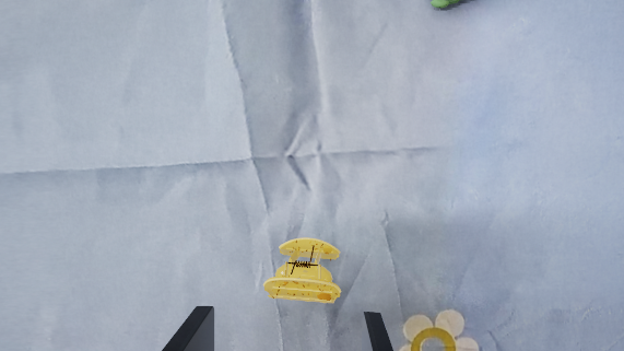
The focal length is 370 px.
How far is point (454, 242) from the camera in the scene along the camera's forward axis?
209 millimetres

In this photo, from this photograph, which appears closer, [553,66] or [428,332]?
[553,66]

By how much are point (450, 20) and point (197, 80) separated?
139mm

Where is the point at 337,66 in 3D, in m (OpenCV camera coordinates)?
(0.014, -0.060, 0.203)

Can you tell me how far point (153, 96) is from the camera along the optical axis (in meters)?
0.203

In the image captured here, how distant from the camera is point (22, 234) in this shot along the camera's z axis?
215mm

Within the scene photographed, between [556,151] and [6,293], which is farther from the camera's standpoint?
[6,293]

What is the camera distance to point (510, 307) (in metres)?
0.210

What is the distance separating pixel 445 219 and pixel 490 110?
0.063 m

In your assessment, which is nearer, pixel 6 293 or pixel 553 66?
pixel 553 66

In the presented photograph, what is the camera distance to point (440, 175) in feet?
0.675

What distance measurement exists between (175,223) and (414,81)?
0.157 metres

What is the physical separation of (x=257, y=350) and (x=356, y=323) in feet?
0.208

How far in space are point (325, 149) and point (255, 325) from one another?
114 millimetres

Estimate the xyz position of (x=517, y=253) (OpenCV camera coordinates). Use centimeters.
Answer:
(11.5, 4.3, 20.7)

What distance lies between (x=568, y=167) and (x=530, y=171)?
0.019 m

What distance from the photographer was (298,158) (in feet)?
0.688

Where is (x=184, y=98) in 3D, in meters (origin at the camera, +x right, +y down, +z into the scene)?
(-0.070, -0.042, 0.202)

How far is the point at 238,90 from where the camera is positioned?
202 mm

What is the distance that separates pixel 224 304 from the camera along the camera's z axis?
222 mm

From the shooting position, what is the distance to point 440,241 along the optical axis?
0.686 feet
